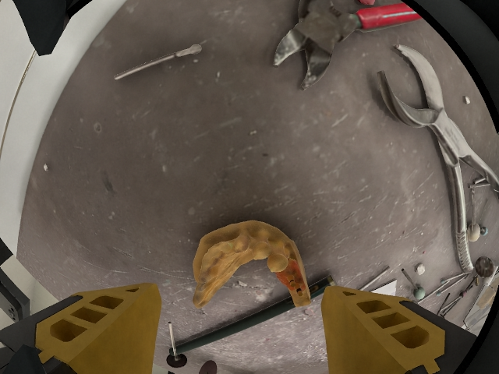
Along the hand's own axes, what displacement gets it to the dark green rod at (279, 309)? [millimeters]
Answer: Right: 21 mm; down: 28 mm; forward: 15 mm.
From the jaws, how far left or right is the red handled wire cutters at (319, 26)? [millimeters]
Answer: Right: 31 mm.
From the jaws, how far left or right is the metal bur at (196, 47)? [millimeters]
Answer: Left: 17 mm.
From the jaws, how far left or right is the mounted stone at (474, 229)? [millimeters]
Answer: Right: 166 mm.
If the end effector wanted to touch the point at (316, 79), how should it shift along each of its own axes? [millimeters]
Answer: Right: 30 mm; up: 88 mm; forward: 16 mm.
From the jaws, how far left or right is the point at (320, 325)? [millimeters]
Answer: Right: 53 mm.
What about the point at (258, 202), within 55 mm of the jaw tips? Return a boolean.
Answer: True
